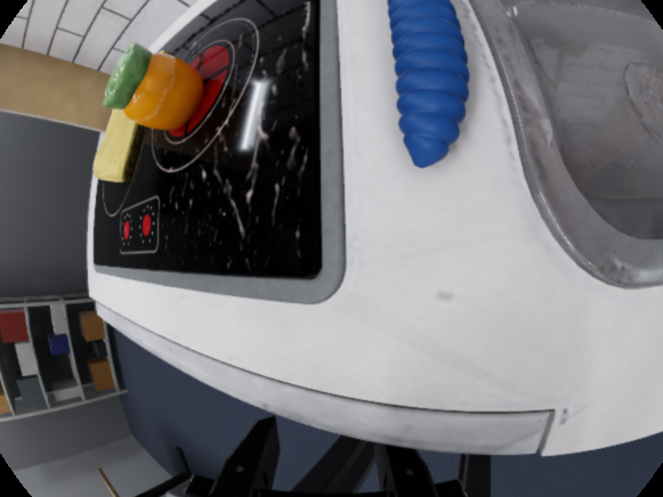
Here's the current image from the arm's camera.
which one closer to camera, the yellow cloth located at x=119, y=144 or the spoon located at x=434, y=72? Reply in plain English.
It's the spoon.
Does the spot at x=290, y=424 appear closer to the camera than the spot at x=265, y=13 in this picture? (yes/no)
no
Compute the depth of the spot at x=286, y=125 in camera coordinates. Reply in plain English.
The depth is 8.5 cm.
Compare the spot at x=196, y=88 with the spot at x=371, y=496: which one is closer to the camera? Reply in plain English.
Pretty sure it's the spot at x=371, y=496.
